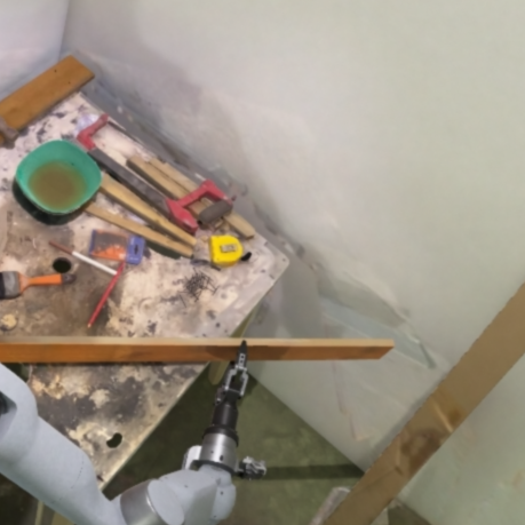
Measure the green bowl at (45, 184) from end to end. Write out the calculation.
True size ≈ 16.2 cm
Edge pixels: (32, 150), (84, 203)
Size in the image = √((84 - 32)² + (203 - 150)²) = 74 px
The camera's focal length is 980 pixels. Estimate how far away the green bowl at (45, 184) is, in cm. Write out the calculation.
Depth = focal length · true size / size in the image = 980 · 16.2 / 74 = 214.5 cm
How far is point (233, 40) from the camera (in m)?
1.981
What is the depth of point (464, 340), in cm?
203.7
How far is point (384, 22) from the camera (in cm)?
170.6
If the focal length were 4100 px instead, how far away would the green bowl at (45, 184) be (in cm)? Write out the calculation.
Depth = focal length · true size / size in the image = 4100 · 16.2 / 74 = 897.6 cm
